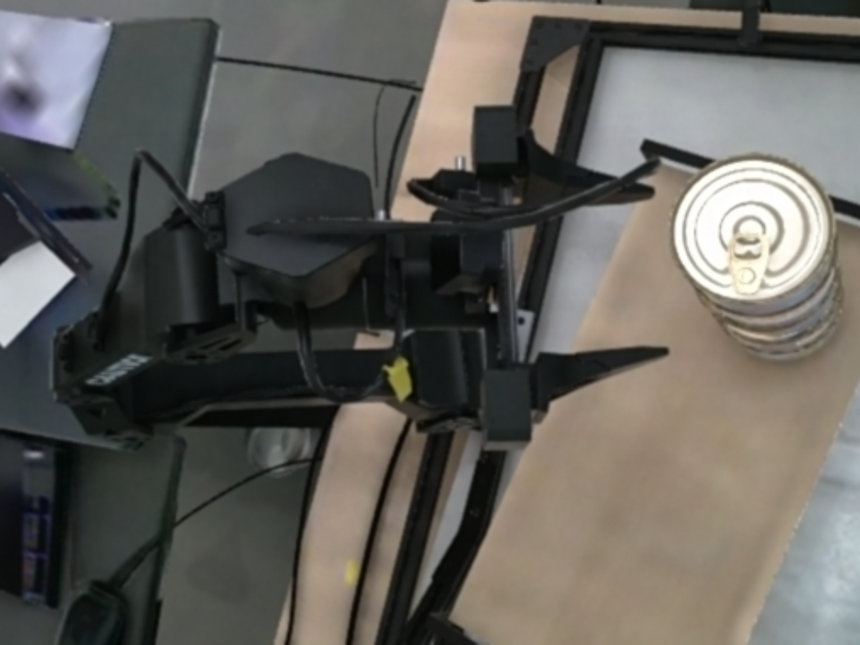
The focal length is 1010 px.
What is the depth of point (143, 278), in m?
0.545
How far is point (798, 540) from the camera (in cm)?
81.9
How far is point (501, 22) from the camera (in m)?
1.064
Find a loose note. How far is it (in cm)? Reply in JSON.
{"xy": [21, 278], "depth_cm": 107.8}
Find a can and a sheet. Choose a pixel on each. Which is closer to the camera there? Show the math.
Can: at (759, 263), depth: about 54.8 cm
Sheet: at (44, 93), depth: about 113.5 cm
Compare the depths: 54.8 < 113.5
Closer to the camera: can
